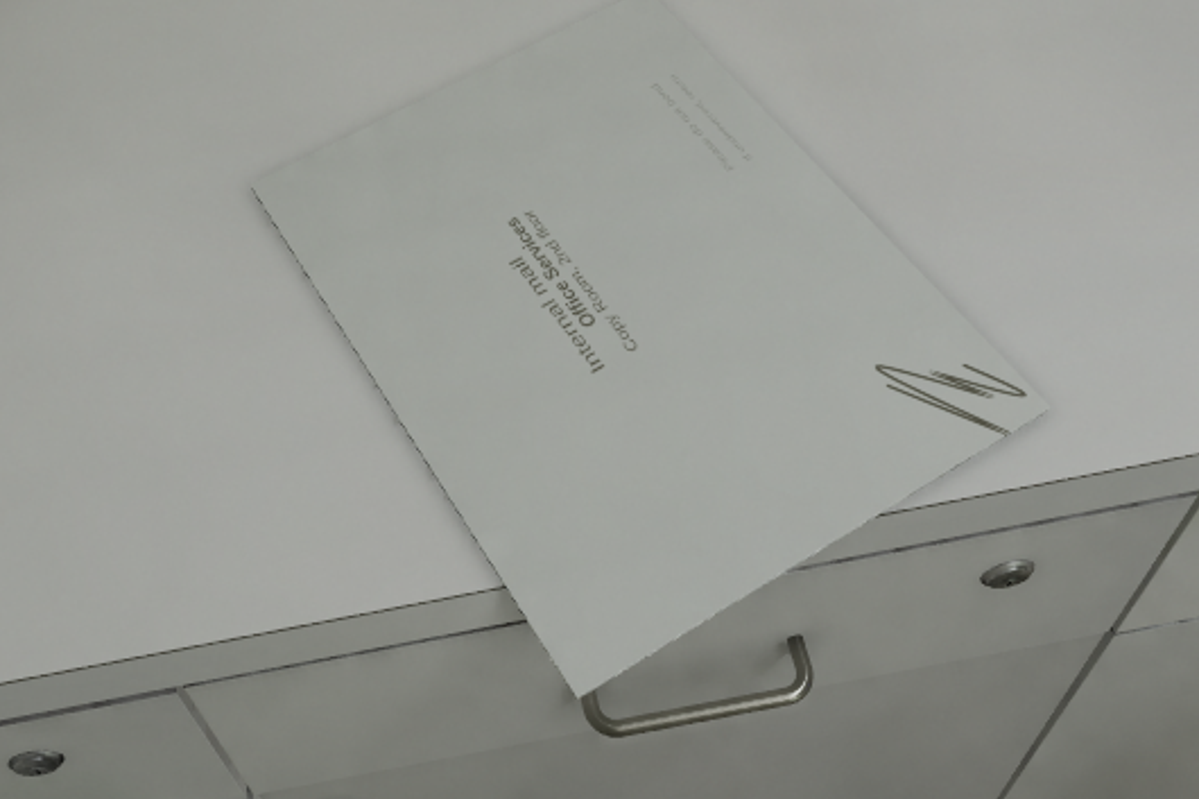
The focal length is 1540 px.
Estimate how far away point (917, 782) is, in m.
0.968
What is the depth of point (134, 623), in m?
0.633
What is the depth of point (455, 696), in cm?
72.1
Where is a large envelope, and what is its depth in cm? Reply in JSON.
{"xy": [725, 419], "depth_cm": 65.8}
